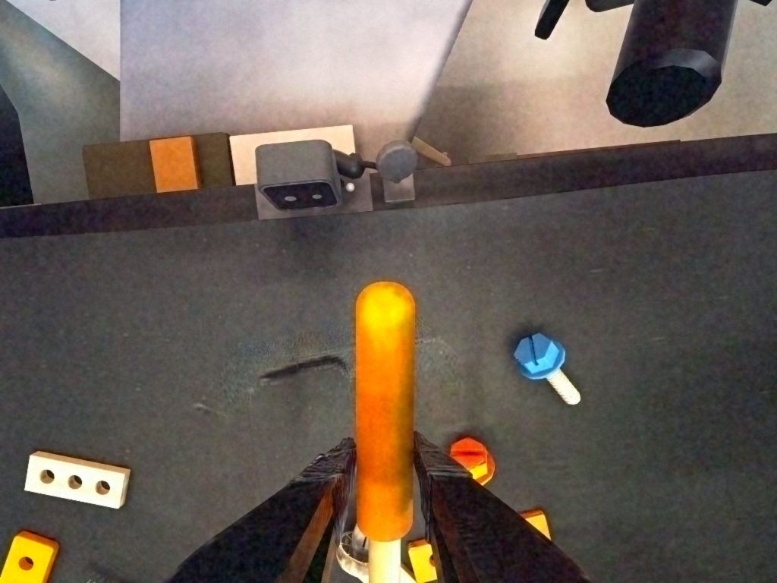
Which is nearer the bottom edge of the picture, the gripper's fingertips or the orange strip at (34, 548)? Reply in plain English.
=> The orange strip at (34, 548) is closer to the bottom edge than the gripper's fingertips.
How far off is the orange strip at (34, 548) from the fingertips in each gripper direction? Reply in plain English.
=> To land the fingertips on the orange strip at (34, 548), translate the gripper 26.8 cm to the left, 17.0 cm down and 7.7 cm forward.
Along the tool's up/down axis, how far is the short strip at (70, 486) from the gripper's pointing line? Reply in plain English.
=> To line the gripper up with the short strip at (70, 486) in its own frame, it must move 12.3 cm down.
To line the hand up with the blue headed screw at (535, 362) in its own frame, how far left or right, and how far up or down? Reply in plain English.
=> The sideways and vertical offset from the gripper's axis to the blue headed screw at (535, 362) is 10.2 cm to the right and 2.3 cm down.
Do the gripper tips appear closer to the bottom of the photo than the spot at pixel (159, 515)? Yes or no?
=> No.
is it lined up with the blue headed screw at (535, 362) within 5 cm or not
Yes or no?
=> no
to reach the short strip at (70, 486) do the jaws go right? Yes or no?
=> no
